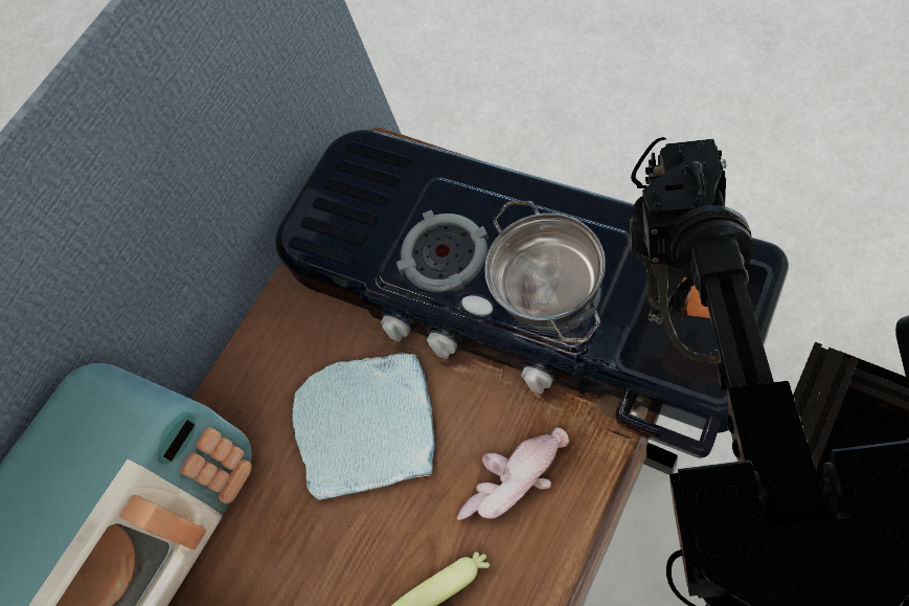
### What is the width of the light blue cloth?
12.6 cm

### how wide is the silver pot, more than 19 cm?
no

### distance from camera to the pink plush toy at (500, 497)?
71.3 cm

